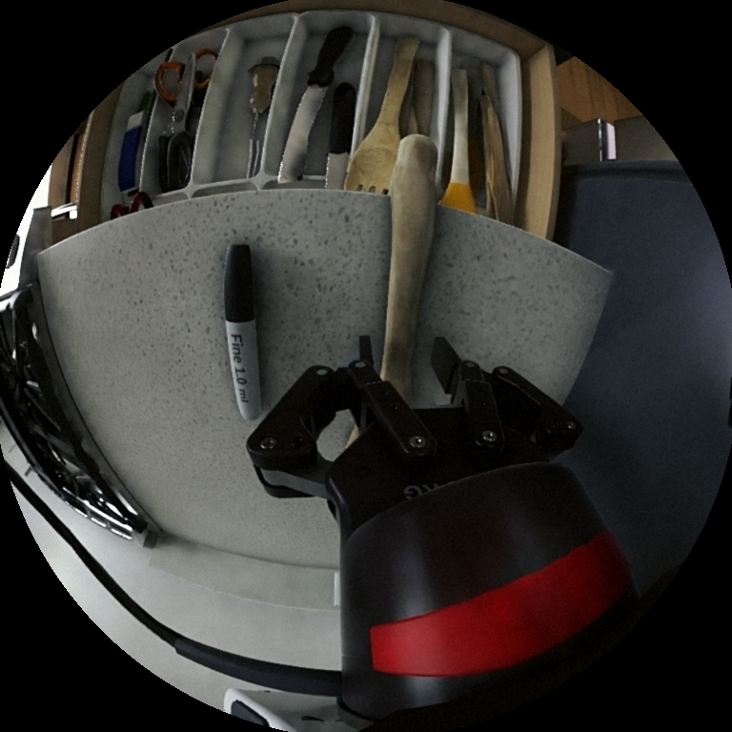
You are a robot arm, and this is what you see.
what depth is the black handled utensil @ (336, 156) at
approximately 206 mm
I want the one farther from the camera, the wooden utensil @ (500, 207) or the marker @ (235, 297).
the wooden utensil
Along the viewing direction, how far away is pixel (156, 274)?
approximately 150 mm
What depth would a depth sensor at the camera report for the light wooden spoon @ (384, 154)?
approximately 200 mm
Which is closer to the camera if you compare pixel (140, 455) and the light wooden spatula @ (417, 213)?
the light wooden spatula @ (417, 213)
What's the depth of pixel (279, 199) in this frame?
approximately 136 mm
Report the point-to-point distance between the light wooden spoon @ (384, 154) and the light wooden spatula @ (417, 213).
approximately 137 mm
